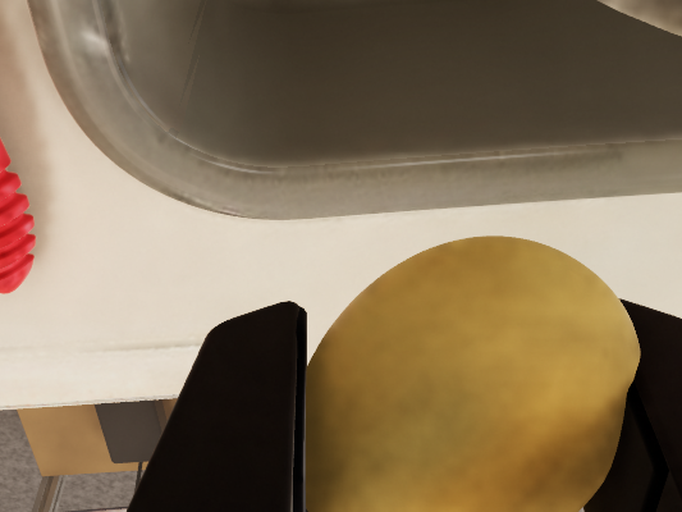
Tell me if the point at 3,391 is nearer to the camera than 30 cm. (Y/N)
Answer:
Y
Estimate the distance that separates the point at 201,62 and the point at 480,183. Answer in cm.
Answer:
around 6.2 cm
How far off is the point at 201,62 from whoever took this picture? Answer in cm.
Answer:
around 18.8 cm
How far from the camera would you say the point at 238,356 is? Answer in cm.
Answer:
around 10.0 cm
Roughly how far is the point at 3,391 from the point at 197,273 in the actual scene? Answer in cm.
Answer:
around 5.6 cm
